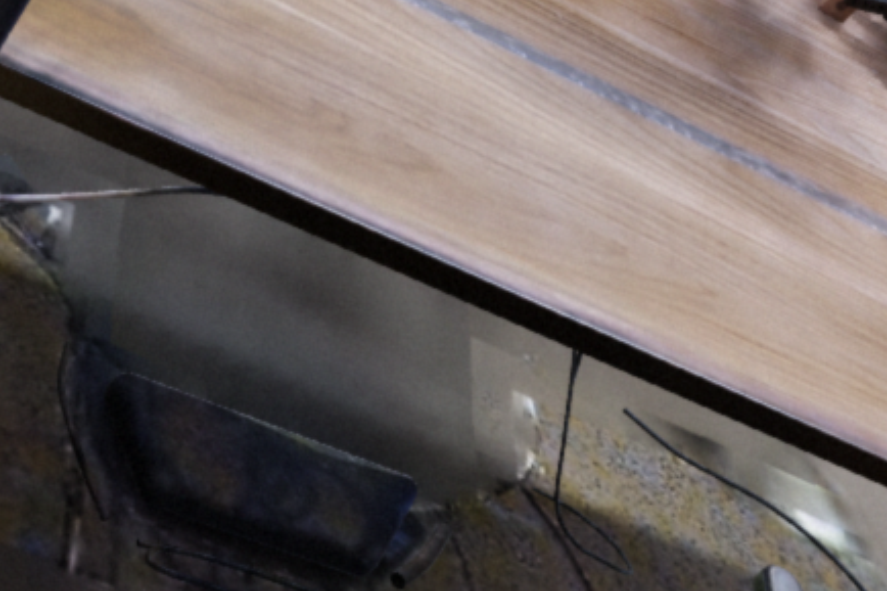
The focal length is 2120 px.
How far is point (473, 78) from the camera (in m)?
1.538
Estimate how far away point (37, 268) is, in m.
2.436
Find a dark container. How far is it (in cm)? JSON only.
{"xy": [199, 467], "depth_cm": 231.8}
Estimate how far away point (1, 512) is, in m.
2.197
